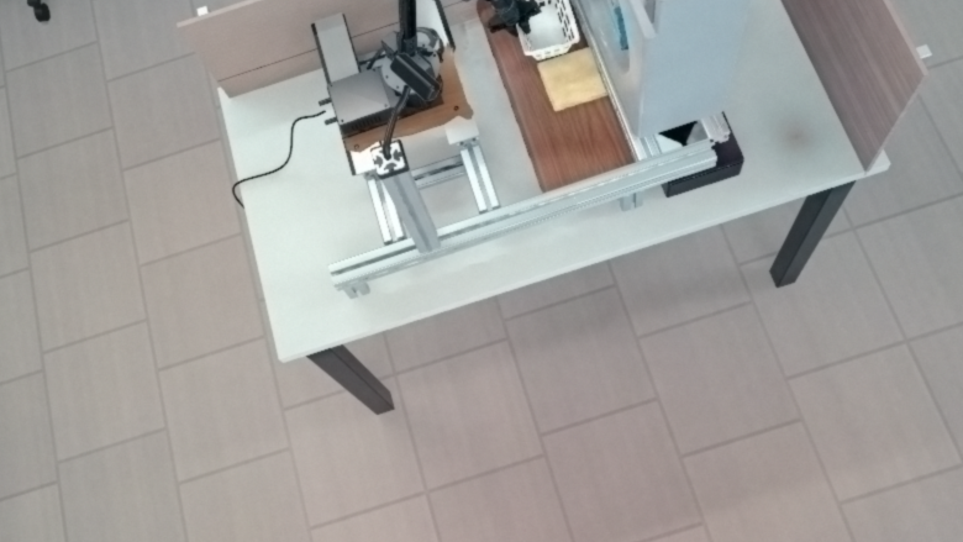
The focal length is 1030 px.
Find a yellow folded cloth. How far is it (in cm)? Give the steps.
Location: (580, 80)
Edges: (545, 88), (598, 70)
Size in pixels = √((598 - 545)² + (88 - 70)²) = 56 px
Actual size ≈ 10.2 cm
Distance from the camera = focal length × actual size / size in pixels = 1030 × 10.2 / 56 = 187.6 cm
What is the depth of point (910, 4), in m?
2.799
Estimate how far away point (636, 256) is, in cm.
265.7
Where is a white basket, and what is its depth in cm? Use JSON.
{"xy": [552, 40], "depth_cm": 189.8}
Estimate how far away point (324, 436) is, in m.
2.604
